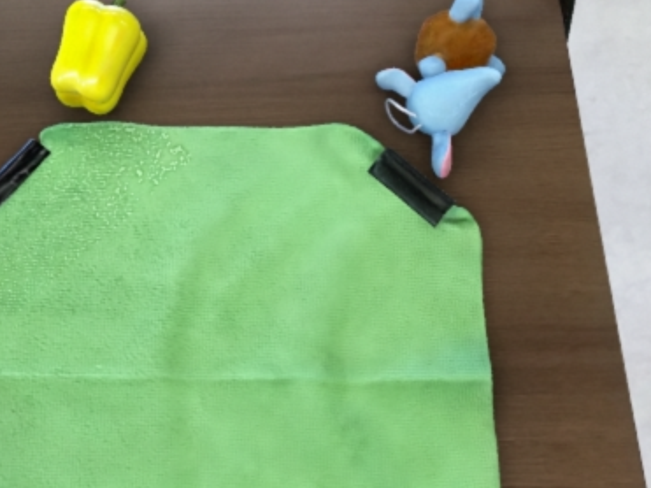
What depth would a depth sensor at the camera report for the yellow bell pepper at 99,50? 49.0cm
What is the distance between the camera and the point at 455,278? 49.6cm
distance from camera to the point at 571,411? 47.6cm
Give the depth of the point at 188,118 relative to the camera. 52.3cm
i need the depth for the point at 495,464 46.0cm
